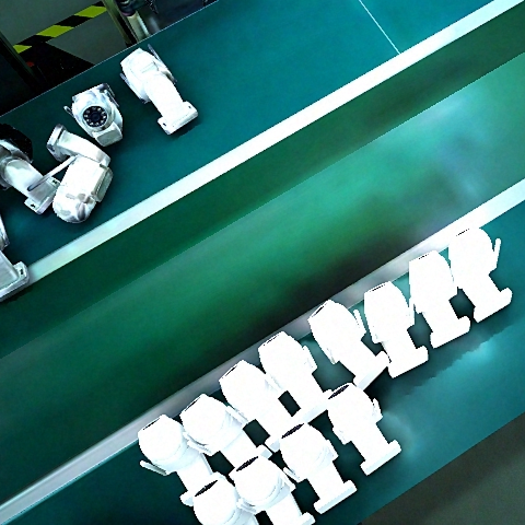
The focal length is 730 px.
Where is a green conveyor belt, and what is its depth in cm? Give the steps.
Location: (508, 73)
Opposite edges: (235, 166), (319, 303)
Size in pixels = √((319 − 235)² + (303 − 166)²) = 161 px
Actual size ≈ 37.5 cm
Distance from the camera = focal length × actual size / size in pixels = 730 × 37.5 / 161 = 170.0 cm
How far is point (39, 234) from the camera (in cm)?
161.9
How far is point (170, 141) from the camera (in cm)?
167.9
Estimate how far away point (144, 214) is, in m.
1.63
